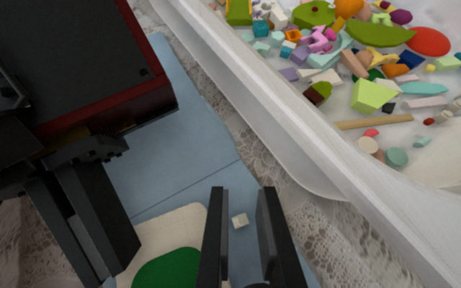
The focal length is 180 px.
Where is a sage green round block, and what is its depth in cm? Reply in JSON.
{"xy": [396, 154], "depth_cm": 14.3}
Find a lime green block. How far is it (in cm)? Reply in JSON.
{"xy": [372, 99], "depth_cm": 16.3}
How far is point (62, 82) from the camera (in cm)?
8.6
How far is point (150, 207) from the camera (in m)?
0.141
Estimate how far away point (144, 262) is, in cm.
11.3
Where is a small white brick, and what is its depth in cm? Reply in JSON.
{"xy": [237, 219], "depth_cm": 12.4}
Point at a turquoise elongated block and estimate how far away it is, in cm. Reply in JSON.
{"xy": [419, 91], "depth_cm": 17.5}
